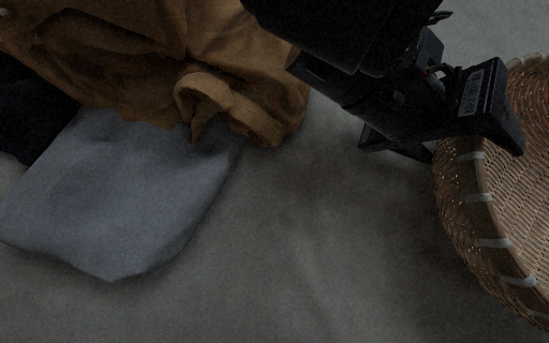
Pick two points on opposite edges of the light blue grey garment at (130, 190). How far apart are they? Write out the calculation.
True span ≈ 14.4 cm
Edges: (52, 142), (194, 230)
Span in the image = √((194 - 52)² + (230 - 142)²) = 167 px
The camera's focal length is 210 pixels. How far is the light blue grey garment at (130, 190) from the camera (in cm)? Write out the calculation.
Depth = focal length · true span / span in the image = 210 · 14.4 / 167 = 18.1 cm
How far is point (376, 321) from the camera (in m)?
0.23
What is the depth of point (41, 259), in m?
0.19
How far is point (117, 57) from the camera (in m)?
0.19
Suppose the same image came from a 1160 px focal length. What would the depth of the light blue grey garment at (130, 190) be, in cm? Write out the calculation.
Depth = focal length · true span / span in the image = 1160 · 14.4 / 167 = 100.0 cm
